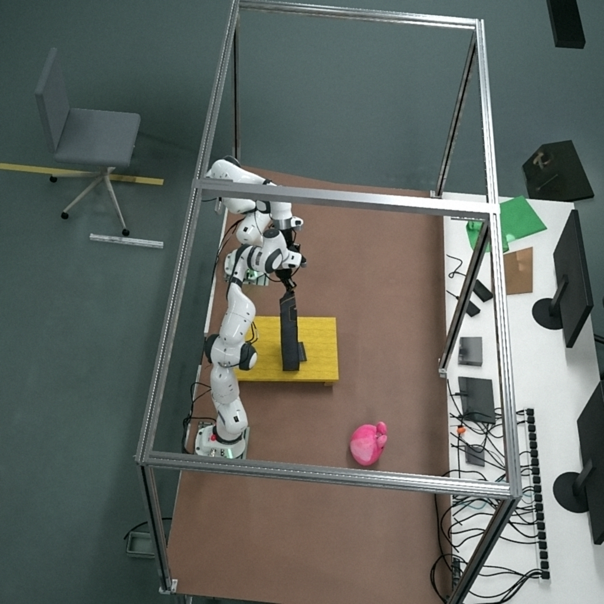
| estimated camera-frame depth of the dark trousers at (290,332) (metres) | 4.1 |
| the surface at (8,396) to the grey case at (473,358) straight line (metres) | 2.6 |
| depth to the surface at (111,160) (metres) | 5.6 |
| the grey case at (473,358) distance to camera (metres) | 4.5 |
